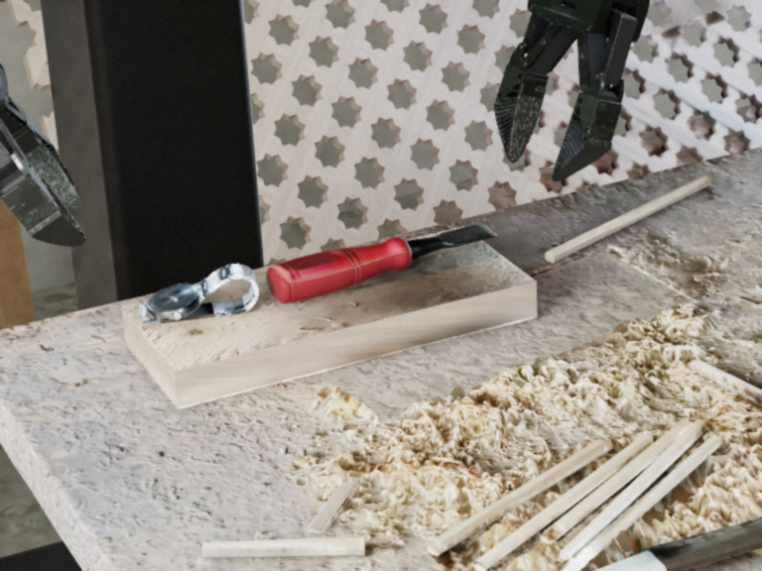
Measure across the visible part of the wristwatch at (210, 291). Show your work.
True size ~ 8.6 cm
Opposite edges: (147, 300), (257, 285)
Size in pixels = sqrt((257 - 147)**2 + (300 - 285)**2) = 111 px
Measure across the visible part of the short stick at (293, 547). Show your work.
True size ~ 10.7 cm
Opposite edges: (202, 550), (364, 545)
Size in pixels = sqrt((364 - 202)**2 + (550 - 545)**2) = 162 px
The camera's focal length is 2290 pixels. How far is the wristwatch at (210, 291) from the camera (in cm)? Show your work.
Distance from the camera = focal length * true size / size in pixels = 2290 * 8.6 / 111 = 177.4 cm
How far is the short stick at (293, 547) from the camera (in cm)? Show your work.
Distance from the camera = focal length * true size / size in pixels = 2290 * 10.7 / 162 = 151.3 cm
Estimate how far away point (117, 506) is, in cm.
156.9
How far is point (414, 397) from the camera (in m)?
1.68
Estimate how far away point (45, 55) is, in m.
3.13
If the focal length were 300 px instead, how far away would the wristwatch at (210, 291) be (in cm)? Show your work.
Distance from the camera = focal length * true size / size in pixels = 300 * 8.6 / 111 = 23.2 cm
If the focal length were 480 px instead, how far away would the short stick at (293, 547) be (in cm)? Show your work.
Distance from the camera = focal length * true size / size in pixels = 480 * 10.7 / 162 = 31.7 cm
